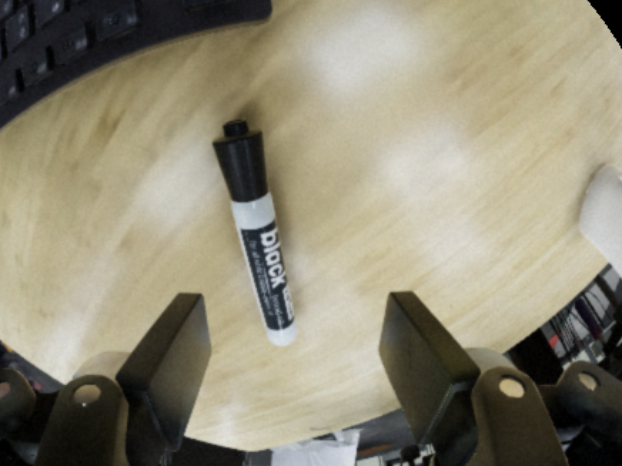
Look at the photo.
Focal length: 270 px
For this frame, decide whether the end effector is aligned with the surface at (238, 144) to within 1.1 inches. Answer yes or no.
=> no
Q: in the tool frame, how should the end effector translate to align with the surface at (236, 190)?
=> left by 0.8 inches; up by 1.4 inches
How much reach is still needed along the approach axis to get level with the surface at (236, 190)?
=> 1.1 inches
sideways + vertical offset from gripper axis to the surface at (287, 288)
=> left by 0.1 inches; down by 0.5 inches
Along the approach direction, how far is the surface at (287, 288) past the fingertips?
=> 2.0 inches
